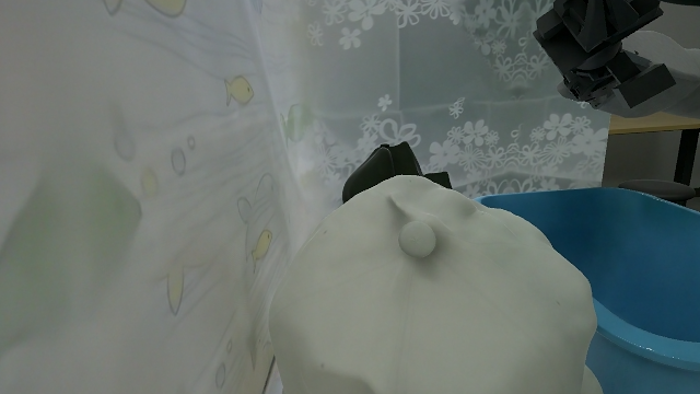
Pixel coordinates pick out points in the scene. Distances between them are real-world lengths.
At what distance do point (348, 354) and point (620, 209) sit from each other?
51.9 cm

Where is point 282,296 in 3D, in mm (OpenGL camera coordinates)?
(-31, -46, -173)

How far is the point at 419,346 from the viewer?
133mm

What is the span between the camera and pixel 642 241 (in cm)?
47.1

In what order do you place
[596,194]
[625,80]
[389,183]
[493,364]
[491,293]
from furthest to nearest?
[596,194]
[625,80]
[389,183]
[491,293]
[493,364]

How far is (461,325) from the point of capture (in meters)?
0.14

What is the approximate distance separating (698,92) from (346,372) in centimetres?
69.2

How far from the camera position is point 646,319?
466 millimetres

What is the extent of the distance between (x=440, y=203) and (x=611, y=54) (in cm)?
39.2

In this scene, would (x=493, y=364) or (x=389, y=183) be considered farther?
(x=389, y=183)

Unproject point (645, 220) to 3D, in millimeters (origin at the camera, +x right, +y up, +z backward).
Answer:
(369, -29, -465)

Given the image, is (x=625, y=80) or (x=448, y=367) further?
(x=625, y=80)

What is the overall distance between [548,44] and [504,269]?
378 millimetres

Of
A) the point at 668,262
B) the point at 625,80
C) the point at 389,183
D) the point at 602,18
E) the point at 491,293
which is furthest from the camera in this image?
the point at 668,262

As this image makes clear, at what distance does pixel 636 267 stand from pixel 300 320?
512 millimetres

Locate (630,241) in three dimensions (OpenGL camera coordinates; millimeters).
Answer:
(369, -58, -491)

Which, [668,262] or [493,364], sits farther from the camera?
[668,262]

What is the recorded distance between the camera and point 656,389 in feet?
0.76

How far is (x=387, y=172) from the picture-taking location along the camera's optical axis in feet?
1.71

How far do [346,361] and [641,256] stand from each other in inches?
19.92

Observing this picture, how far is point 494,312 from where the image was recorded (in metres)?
0.14

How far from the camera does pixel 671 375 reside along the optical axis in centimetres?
22.4

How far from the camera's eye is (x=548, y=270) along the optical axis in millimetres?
172
